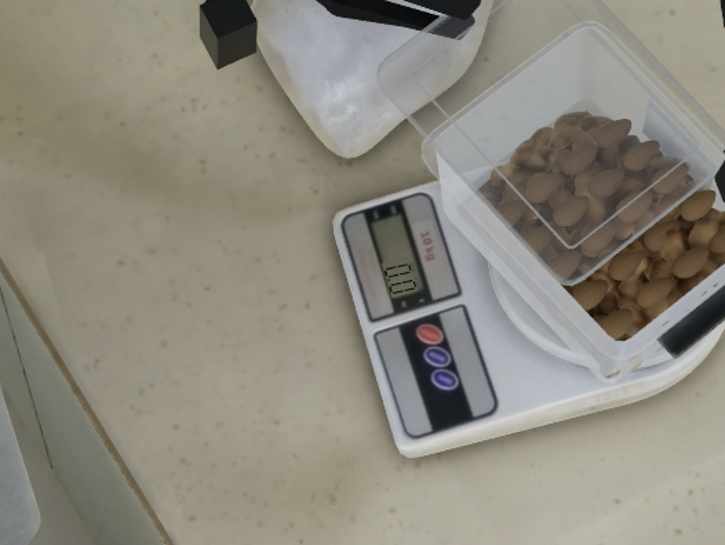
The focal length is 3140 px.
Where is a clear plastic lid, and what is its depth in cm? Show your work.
Position in the image: (572, 195)
Endpoints: (471, 189), (636, 37)
Size in the image = √((636 − 471)² + (189 − 37)²) = 224 px
Actual size ≈ 12.8 cm
Depth = focal length × actual size / size in the image = 3140 × 12.8 / 224 = 179.4 cm
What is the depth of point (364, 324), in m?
1.78
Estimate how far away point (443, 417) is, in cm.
175.1
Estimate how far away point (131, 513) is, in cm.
210.4
